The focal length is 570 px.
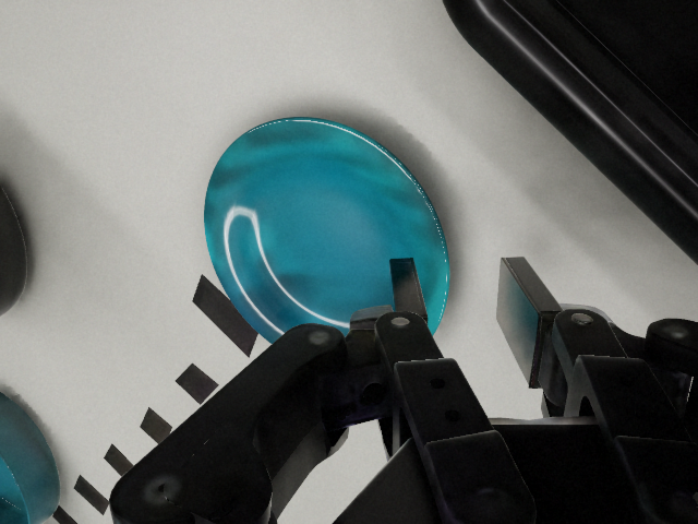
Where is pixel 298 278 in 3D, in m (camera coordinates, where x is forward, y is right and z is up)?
(0.229, -0.020, -0.007)

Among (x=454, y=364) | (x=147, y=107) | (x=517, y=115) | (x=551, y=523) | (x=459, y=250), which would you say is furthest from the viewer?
(x=147, y=107)

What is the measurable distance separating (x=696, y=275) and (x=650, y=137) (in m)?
0.060

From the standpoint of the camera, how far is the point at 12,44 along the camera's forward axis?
251 mm

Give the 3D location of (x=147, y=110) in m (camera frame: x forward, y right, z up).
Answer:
(0.234, -0.083, 0.062)

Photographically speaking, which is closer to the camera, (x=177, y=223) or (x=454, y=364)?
(x=454, y=364)

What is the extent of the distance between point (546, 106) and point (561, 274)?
0.217 feet

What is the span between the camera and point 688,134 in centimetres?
15.7

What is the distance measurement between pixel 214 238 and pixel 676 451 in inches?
7.20

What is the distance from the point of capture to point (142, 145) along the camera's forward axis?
0.242m

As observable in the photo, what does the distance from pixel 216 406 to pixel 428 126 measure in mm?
123

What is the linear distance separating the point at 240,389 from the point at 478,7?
4.18 inches

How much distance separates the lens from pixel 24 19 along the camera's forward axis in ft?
0.797

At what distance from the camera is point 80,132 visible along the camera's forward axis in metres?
0.254

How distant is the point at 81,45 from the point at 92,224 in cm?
8.2

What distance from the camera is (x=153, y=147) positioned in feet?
0.789

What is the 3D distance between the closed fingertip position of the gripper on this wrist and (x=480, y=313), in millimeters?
38

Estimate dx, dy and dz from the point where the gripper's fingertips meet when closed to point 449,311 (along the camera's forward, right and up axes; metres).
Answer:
(0.038, 0.006, -0.010)

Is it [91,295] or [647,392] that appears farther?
[91,295]

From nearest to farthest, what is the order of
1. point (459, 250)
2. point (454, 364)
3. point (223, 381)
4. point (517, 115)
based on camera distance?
point (454, 364) → point (517, 115) → point (459, 250) → point (223, 381)

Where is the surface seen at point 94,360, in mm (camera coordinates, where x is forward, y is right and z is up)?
(313, -140, -54)

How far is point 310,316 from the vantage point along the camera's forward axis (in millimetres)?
233

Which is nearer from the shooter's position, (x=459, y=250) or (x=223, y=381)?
(x=459, y=250)

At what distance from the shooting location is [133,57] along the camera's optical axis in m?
0.227

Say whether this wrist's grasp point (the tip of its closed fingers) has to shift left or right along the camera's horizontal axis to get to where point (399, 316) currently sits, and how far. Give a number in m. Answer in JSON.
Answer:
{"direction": "left", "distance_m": 0.020}

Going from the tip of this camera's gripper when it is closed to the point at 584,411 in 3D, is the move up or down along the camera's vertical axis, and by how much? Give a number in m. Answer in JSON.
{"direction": "down", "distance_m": 0.020}

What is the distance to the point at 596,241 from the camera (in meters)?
0.181
